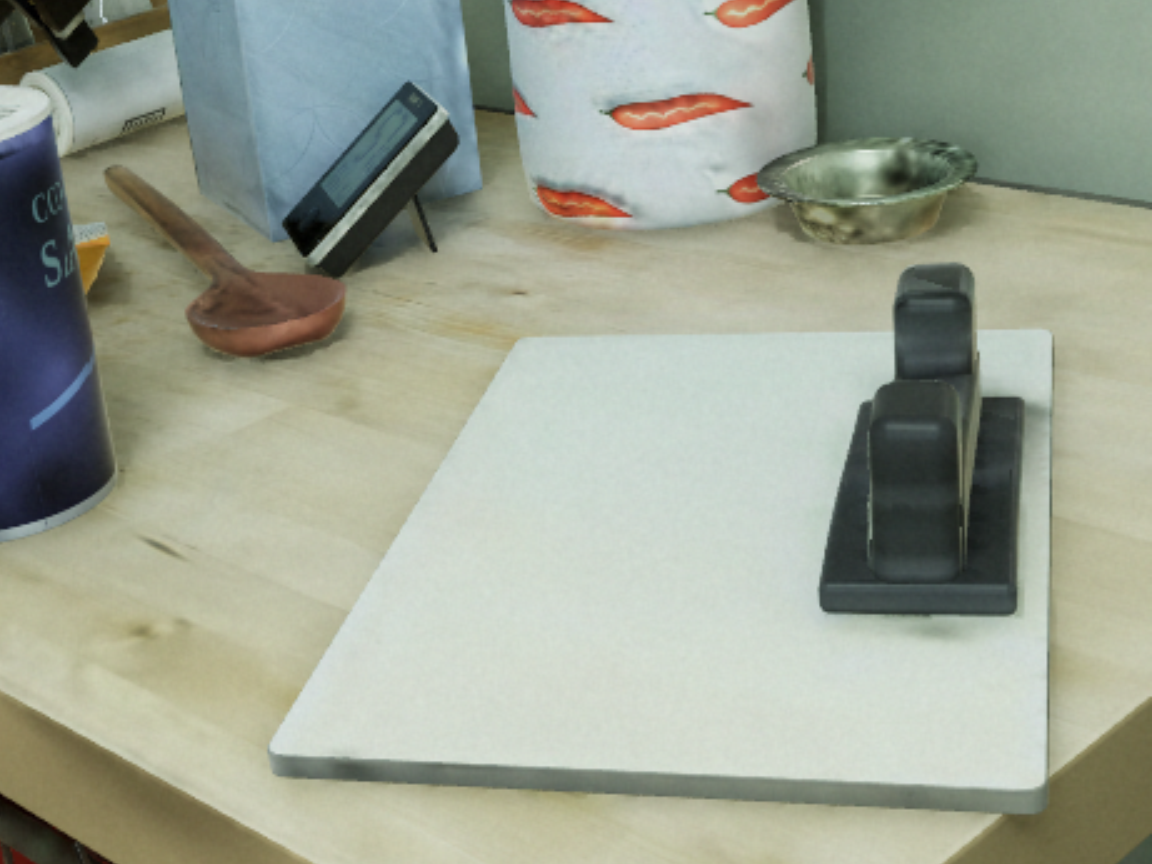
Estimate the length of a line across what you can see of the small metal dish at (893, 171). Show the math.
Physical size ≈ 7.6 cm
Edge pixels: (762, 191), (946, 191)
Size in pixels = 946 - 762 = 184 px
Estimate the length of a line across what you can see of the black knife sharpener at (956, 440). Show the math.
Physical size ≈ 5.4 cm
Edge pixels: (852, 436), (1024, 443)
Size in pixels = sqrt((1024 - 852)^2 + (443 - 436)^2) = 172 px
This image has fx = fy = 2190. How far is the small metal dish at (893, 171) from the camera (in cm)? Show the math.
Depth = focal length * physical size / size in pixels = 2190 * 7.6 / 184 = 90.5 cm
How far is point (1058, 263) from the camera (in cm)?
86.9
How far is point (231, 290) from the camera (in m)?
0.937
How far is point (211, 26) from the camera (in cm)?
103.7
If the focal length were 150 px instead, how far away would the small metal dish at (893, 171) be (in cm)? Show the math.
Depth = focal length * physical size / size in pixels = 150 * 7.6 / 184 = 6.2 cm
